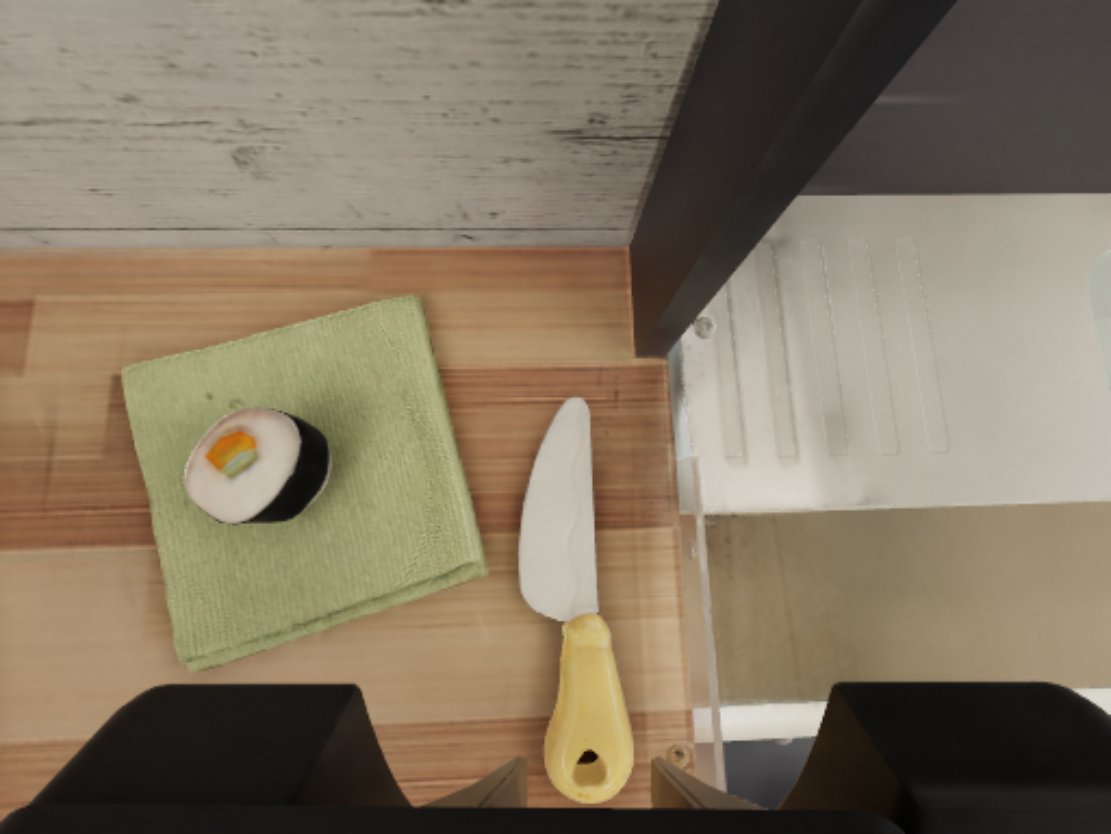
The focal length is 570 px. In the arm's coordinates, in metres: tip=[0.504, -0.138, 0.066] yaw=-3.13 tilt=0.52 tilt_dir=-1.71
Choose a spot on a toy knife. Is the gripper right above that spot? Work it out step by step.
Toy knife: at (547, 561)
Spot straight below the gripper: (578, 728)
Gap right in the image ≈ -0.009 m
Gap up in the image ≈ 0.048 m
Image right, in the arm's axes = (cos(yaw), sin(yaw)) = (cos(-3.13), sin(-3.13)) = (-1.000, -0.012)
Image up, in the arm's axes = (-sin(yaw), cos(yaw)) = (0.012, -1.000)
Move = gap right × image right + gap up × image up = -0.009 × (-1.000, -0.012) + 0.048 × (0.012, -1.000) = (0.010, -0.048) m
Goal = tip + move = (0.504, -0.138) + (0.010, -0.048) = (0.514, -0.186) m
Length of the move = √(0.010² + (-0.048)²) = 0.049 m
Lined up (within 0.02 m)? 0.049 ≥ 0.02, so no
